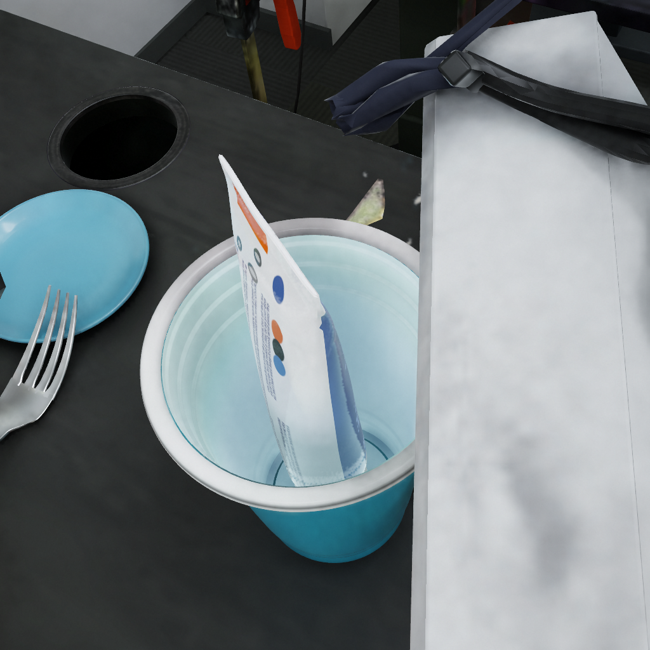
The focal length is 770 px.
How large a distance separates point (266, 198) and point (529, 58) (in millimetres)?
285

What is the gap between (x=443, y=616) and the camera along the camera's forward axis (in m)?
0.12

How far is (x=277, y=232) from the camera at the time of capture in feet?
0.84

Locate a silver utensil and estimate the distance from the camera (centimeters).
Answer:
[26, 407], 36.7 centimeters

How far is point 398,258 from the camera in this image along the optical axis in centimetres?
24.6

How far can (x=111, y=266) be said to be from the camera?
0.41 metres

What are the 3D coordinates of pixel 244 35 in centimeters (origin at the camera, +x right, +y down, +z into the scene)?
(-6.6, -23.6, 62.9)

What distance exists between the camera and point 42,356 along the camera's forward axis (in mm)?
375

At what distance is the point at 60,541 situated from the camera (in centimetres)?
33.2

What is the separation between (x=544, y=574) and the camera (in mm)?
122

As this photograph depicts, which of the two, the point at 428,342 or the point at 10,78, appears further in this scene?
the point at 10,78

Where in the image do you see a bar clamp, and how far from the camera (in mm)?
(235, 18), 608 mm

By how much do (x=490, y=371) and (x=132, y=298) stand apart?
0.967 feet

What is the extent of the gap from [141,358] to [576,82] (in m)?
0.15

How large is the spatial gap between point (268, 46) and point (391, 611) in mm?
1549

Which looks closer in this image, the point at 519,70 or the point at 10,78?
the point at 519,70

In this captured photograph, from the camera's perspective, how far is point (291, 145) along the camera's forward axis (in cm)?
44.8

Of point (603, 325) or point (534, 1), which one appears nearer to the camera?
point (603, 325)

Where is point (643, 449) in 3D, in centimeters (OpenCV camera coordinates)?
(5.2, 2.0, 12.6)
